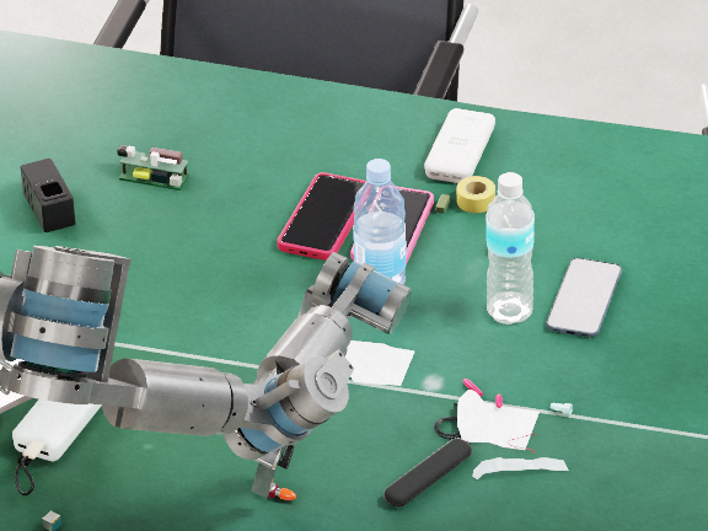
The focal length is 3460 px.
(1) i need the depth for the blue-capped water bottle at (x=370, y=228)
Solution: 4.53 m
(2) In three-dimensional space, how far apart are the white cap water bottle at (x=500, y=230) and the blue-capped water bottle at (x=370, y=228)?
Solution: 0.19 m
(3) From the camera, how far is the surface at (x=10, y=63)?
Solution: 5.04 m
